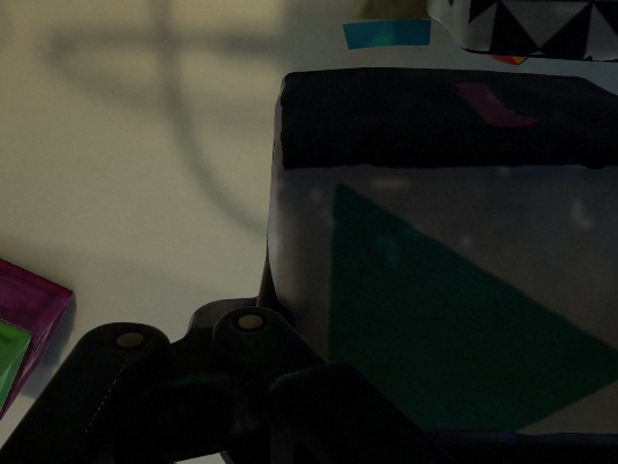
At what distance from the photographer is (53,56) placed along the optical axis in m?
0.355

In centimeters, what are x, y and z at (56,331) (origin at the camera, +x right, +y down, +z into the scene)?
(-14.0, 5.5, 41.0)

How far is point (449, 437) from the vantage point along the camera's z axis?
99mm

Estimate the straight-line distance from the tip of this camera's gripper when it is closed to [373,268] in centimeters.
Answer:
5.3

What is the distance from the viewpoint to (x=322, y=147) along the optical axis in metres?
0.126

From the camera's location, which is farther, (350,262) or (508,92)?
(508,92)

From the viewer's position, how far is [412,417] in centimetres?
13.5

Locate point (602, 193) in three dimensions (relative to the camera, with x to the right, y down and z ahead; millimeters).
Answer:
(48, -6, 119)

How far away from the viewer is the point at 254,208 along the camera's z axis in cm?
38.2

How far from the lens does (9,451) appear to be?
9.0 cm

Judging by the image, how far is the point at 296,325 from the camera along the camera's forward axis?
13.0 centimetres

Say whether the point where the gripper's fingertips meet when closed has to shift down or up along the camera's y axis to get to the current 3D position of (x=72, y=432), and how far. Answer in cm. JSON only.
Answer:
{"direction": "down", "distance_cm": 1.8}

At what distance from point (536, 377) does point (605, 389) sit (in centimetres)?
1.3

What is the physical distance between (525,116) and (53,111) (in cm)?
28.4

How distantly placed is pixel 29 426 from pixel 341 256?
0.054m

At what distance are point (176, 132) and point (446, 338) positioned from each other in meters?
0.265

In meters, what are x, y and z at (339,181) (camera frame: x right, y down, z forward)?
(0.005, -0.008, 0.121)

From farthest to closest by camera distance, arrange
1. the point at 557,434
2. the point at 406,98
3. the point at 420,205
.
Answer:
the point at 406,98, the point at 420,205, the point at 557,434

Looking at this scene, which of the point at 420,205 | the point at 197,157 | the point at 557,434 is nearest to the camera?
the point at 557,434

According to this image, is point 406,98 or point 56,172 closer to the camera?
point 406,98

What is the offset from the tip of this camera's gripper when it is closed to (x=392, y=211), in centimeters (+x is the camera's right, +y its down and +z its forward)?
(-1.8, -1.1, -5.1)

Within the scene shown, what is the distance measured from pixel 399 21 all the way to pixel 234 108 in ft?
0.385

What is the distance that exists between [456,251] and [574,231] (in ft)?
0.065

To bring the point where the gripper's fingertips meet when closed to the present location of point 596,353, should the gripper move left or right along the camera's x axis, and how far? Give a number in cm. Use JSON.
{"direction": "right", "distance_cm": 1.9}

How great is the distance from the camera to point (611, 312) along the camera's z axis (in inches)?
5.00

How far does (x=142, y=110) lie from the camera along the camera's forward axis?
364 millimetres

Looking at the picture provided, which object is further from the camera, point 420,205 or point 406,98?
point 406,98
